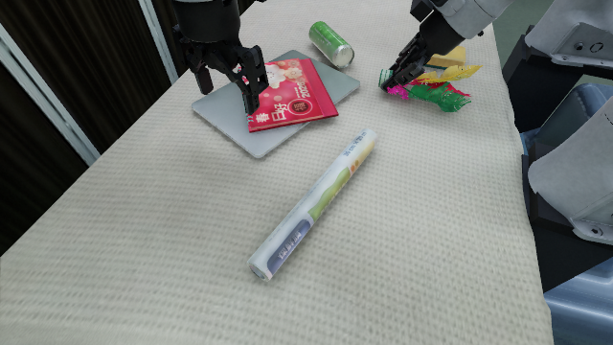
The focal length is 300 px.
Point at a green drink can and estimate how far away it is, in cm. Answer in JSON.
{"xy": [328, 43], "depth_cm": 70.8}
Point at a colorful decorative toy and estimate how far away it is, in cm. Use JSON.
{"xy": [437, 90], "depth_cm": 61.7}
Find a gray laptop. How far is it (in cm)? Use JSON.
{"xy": [220, 106], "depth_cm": 61.0}
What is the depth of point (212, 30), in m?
0.35
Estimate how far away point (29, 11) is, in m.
0.76
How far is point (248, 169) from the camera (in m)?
0.53
